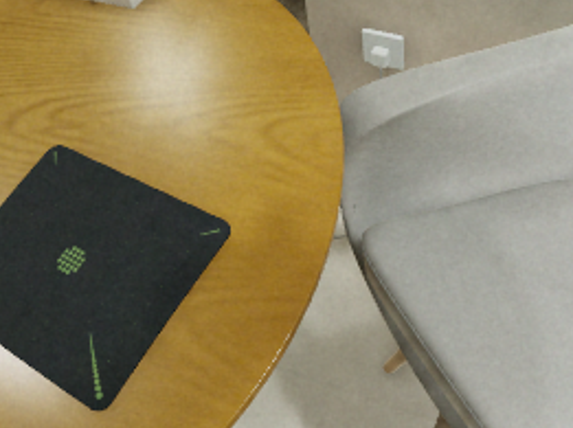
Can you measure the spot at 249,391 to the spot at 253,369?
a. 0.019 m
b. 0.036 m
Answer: a.
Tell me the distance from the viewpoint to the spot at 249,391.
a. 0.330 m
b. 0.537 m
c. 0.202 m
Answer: b.
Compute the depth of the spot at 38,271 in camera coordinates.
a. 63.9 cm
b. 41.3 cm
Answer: a.
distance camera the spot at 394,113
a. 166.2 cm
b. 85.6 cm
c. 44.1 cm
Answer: b.
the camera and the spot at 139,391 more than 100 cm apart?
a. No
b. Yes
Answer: a.
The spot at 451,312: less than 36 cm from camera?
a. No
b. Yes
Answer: a.
